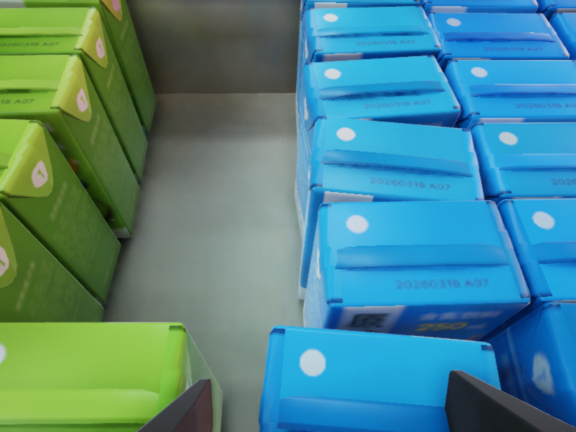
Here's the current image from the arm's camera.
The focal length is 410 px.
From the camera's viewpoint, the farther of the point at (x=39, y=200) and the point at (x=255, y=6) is the point at (x=255, y=6).
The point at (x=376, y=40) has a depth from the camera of 20.2 centimeters.
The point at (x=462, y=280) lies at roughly 12.9 centimeters from the camera.
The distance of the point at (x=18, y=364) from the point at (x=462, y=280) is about 13.1 centimeters.
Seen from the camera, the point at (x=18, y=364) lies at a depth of 11.1 centimeters.
